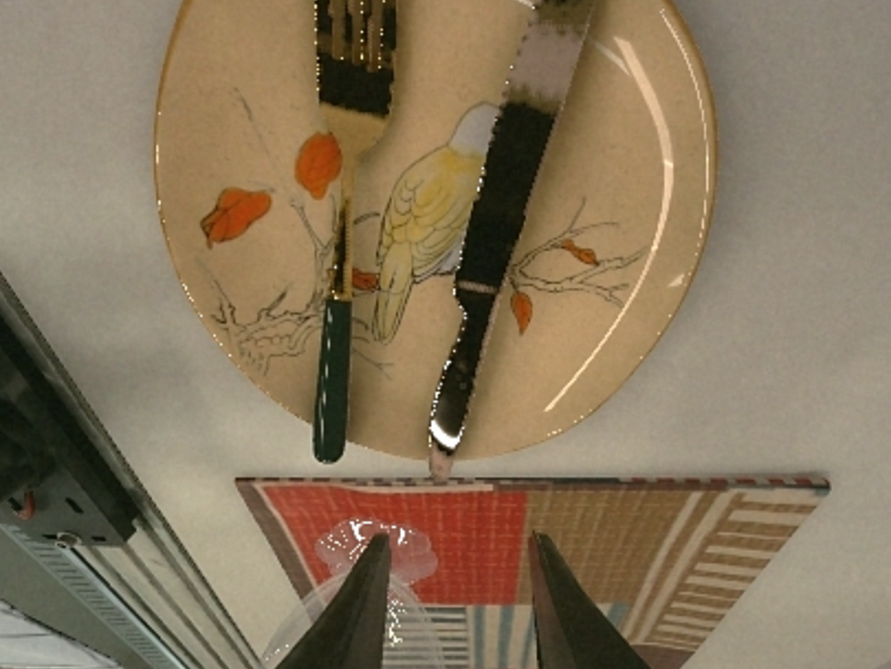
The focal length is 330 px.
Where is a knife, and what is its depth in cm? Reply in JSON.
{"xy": [529, 137], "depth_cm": 10.3}
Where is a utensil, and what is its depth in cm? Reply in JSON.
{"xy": [339, 82], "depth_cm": 10.8}
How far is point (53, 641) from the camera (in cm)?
34.6
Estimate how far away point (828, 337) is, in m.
0.170
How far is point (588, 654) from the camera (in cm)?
6.9
